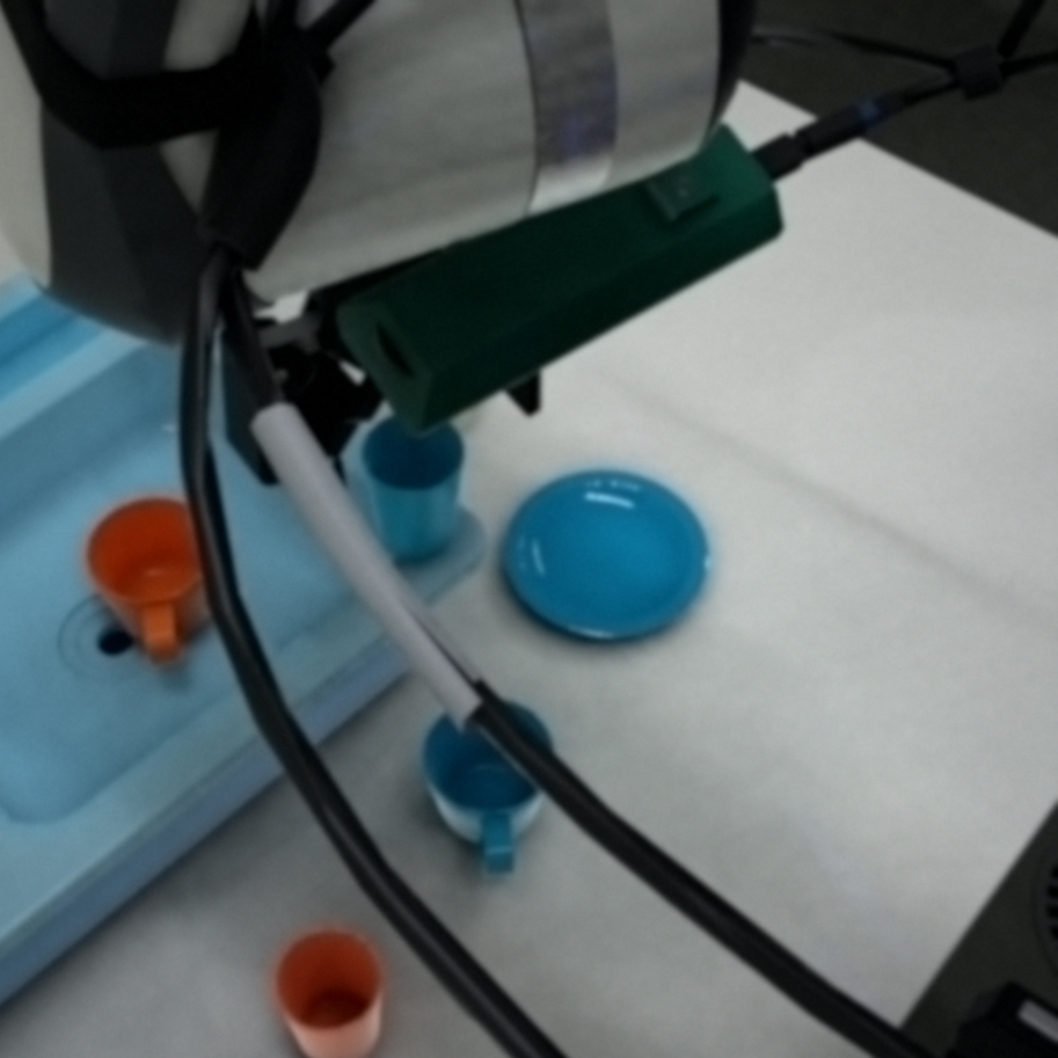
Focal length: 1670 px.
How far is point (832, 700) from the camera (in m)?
0.76
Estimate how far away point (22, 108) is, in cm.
32.3
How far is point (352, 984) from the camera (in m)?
0.67
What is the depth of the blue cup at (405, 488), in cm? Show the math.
True span ≈ 3.8 cm
Edges: (367, 483), (458, 495)
Apparent span = sqrt((458 - 367)^2 + (495 - 483)^2) = 92 px
Distance from the camera = focal length * true span / apparent span = 1670 * 3.8 / 92 = 69.0 cm
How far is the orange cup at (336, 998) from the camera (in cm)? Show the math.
True span ≈ 3.9 cm
Edges: (276, 998), (380, 998)
Apparent span = 380 - 276 = 104 px
Distance from the camera = focal length * true span / apparent span = 1670 * 3.9 / 104 = 62.6 cm
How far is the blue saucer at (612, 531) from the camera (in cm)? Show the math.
True span ≈ 9.8 cm
Edges: (504, 553), (709, 553)
Apparent span = 709 - 504 = 205 px
Distance from the camera = focal length * true span / apparent span = 1670 * 9.8 / 205 = 79.8 cm
